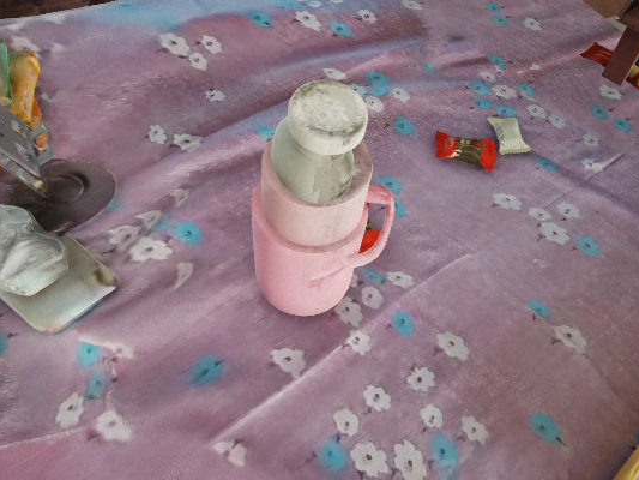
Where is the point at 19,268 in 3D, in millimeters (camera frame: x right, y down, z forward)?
(-222, 21, 408)

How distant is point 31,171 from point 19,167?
0.092ft

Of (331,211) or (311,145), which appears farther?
(331,211)

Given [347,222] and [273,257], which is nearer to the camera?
[347,222]

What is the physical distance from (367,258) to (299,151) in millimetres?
103

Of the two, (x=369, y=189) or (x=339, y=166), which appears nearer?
(x=339, y=166)

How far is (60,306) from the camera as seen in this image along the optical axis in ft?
1.376

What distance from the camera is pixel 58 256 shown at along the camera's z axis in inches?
16.63

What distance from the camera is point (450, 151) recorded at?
0.546 metres

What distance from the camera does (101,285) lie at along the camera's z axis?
0.434 metres

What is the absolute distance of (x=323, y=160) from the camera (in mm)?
304

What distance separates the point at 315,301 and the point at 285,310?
30 mm

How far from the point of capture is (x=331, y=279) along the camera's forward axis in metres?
0.388

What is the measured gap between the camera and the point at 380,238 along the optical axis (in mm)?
383

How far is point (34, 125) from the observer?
19.70 inches

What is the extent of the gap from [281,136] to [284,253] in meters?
0.079

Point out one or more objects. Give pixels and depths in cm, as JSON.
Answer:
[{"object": "red brown candy packet", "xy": [471, 153], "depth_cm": 54.4}, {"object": "pink bottle", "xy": [301, 198], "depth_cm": 32.1}, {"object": "grey slotted stand", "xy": [70, 205], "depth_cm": 47.4}, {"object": "small white packet", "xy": [501, 127], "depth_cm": 57.1}]

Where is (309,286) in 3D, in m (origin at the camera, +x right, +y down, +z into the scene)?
(-0.007, 0.033, 0.389)
